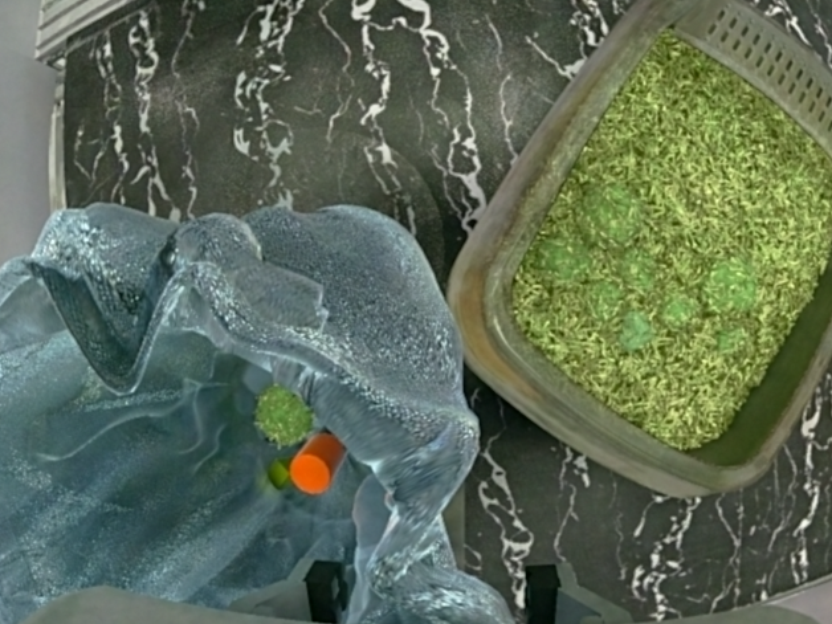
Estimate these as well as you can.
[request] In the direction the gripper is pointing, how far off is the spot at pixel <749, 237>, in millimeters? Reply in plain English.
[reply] The gripper's remaining advance to be level with the spot at pixel <749, 237> is 224 mm.
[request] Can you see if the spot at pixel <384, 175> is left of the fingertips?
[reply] Yes.
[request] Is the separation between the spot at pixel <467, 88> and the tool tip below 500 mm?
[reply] Yes.
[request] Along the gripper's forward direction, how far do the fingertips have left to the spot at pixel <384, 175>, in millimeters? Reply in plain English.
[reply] Projected onto the approach axis, the distance from the fingertips to the spot at pixel <384, 175> comes to 240 mm.
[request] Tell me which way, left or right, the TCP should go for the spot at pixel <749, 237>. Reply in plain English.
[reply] The spot at pixel <749, 237> is positioned to the gripper's right.
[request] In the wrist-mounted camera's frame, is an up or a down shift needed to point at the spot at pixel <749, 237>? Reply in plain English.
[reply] Judging by the wrist camera, the tool tip reaches alignment with the spot at pixel <749, 237> by moving up.
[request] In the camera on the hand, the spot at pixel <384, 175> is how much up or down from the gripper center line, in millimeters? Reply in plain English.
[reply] To line the gripper up with the spot at pixel <384, 175> in its own frame, it must move 187 mm up.
